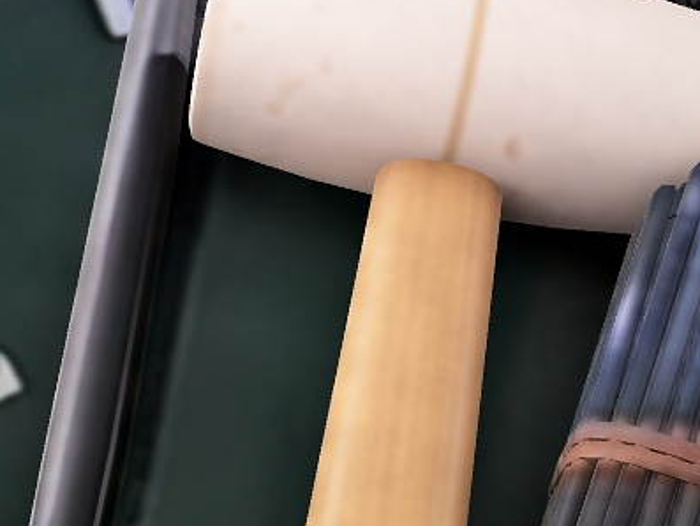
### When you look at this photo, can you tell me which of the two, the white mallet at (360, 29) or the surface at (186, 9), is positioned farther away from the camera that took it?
The surface at (186, 9)

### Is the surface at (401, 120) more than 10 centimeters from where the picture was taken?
Yes

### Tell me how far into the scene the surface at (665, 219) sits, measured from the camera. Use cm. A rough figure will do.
25 centimeters

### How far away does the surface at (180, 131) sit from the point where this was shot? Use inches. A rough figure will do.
11 inches

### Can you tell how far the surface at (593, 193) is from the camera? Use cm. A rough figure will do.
26 centimeters

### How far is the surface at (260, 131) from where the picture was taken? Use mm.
258 millimeters

